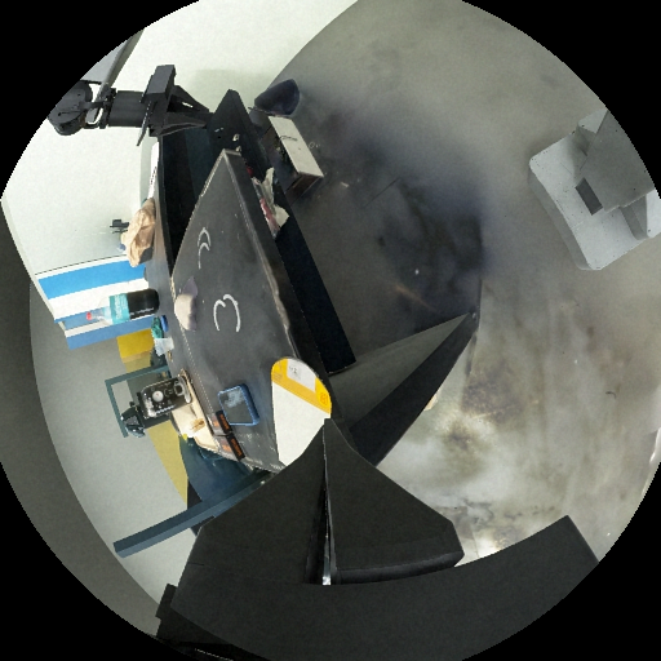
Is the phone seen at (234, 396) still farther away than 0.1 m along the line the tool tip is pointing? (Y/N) Y
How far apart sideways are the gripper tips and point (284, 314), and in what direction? 0.058 m to the left
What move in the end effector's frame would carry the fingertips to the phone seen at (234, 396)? 0.190 m to the left; 0.183 m down; 0.310 m forward
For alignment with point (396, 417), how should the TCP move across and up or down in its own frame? 0.120 m to the right; 0.193 m down
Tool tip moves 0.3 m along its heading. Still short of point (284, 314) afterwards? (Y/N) N
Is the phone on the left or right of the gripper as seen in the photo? Left
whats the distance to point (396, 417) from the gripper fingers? Around 0.347 m
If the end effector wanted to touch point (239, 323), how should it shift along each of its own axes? 0.150 m to the left; 0.027 m down; 0.290 m forward
